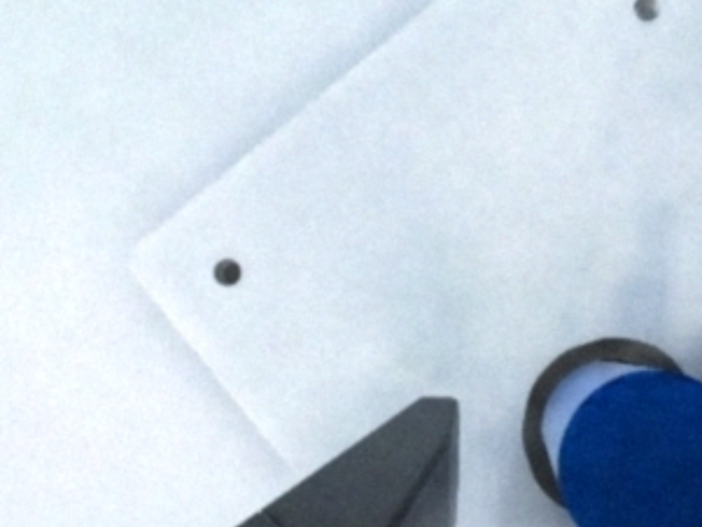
Estimate how far from the lens the surface at (532,413) is.
122 mm

please estimate depth for the surface at (87,465)
140 mm

Along the viewing direction, how far away is the surface at (171,285)?
131 mm

The surface at (337,38): less than 200 mm from camera? (yes/no)
Yes

